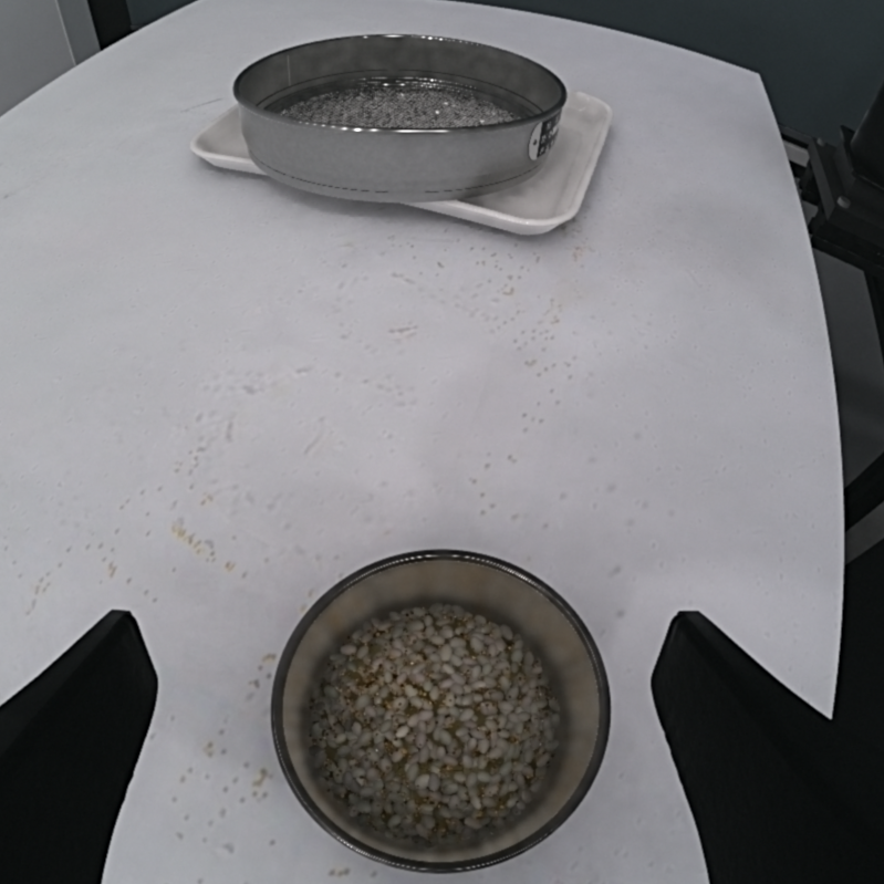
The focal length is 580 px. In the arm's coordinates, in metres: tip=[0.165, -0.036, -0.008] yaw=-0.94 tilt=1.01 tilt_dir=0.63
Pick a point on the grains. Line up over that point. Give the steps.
Grains: at (505, 761)
Where the gripper would land: (407, 696)
Error right in the picture ≈ 0.025 m
Error up in the picture ≈ -0.018 m
Picture right, in the arm's axes = (cos(yaw), sin(yaw)) = (cos(-0.94), sin(-0.94)) = (0.590, -0.808)
Picture up, in the arm's axes = (-sin(yaw), cos(yaw)) = (0.808, 0.590)
Move = error right × picture right + error up × picture up = 0.025 × (0.590, -0.808) + (-0.018) × (0.808, 0.590) = (0.000, -0.031) m
Goal = tip + move = (0.165, -0.036) + (0.000, -0.031) = (0.165, -0.067) m
Length of the move = √(0.000² + (-0.031)²) = 0.031 m
Already lined up (within 0.02 m)? 0.031 ≥ 0.02, so no
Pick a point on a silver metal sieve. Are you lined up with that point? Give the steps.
Silver metal sieve: at (366, 151)
Where the gripper would land: (407, 696)
Error right in the picture ≈ -0.019 m
Error up in the picture ≈ 0.234 m
Picture right, in the arm's axes = (cos(yaw), sin(yaw)) = (cos(-0.94), sin(-0.94)) = (0.590, -0.808)
Picture up, in the arm's axes = (-sin(yaw), cos(yaw)) = (0.808, 0.590)
Move = error right × picture right + error up × picture up = -0.019 × (0.590, -0.808) + 0.234 × (0.808, 0.590) = (0.178, 0.153) m
Goal = tip + move = (0.165, -0.036) + (0.178, 0.153) = (0.343, 0.117) m
Length of the move = √(0.178² + 0.153²) = 0.235 m
Lined up (within 0.02 m)? 0.235 ≥ 0.02, so no
